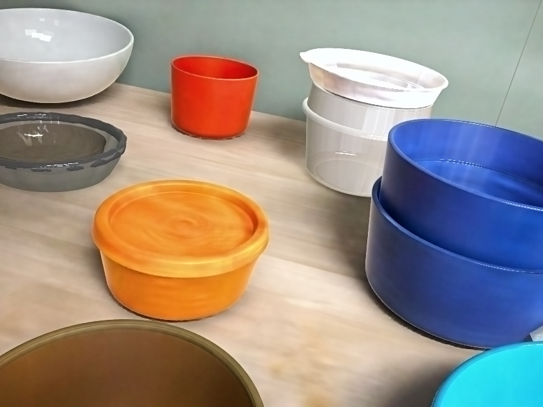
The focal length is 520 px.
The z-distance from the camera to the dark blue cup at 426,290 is 9.1in.
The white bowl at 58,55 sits 19.9in from the camera.
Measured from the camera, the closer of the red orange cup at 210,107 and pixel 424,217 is pixel 424,217.
